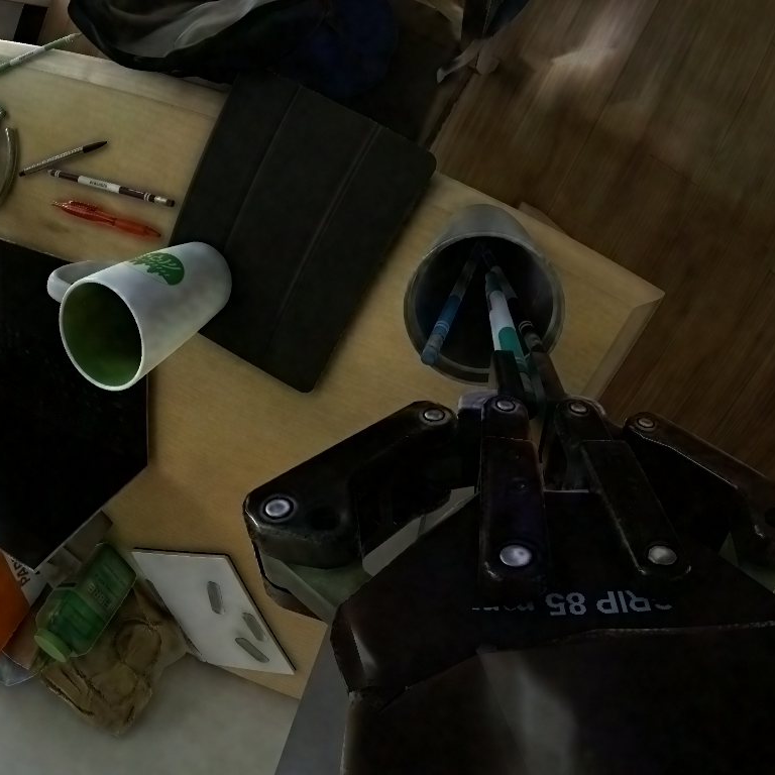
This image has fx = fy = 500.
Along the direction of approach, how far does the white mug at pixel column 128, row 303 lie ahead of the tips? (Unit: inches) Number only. 4.2
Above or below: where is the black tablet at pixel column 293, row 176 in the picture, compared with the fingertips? above
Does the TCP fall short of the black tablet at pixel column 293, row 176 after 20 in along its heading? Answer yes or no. no
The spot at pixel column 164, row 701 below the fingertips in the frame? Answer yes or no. yes
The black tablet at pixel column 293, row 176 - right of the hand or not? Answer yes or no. no
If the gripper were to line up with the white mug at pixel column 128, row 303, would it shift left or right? left
